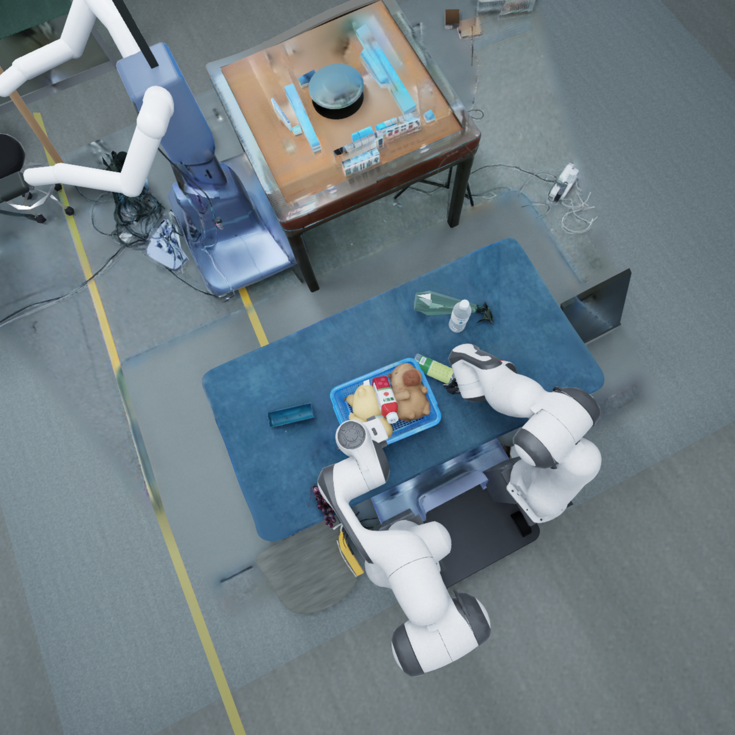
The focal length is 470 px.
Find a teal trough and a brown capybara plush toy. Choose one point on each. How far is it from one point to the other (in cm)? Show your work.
Teal trough: at (305, 409), depth ~ 181.5 cm
Brown capybara plush toy: at (410, 400), depth ~ 167.2 cm
Difference across the image ~ 39.1 cm
Depth difference = 181.5 - 167.2 = 14.3 cm
Total distance = sqrt(difference across the image**2 + depth difference**2) = sqrt(39.1**2 + 14.3**2) = 41.6 cm
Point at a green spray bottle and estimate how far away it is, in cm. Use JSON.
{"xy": [430, 304], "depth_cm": 181.0}
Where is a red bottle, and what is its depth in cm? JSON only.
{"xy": [389, 403], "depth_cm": 166.6}
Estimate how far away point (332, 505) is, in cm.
113.3
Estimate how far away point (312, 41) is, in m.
2.27
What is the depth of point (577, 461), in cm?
110.2
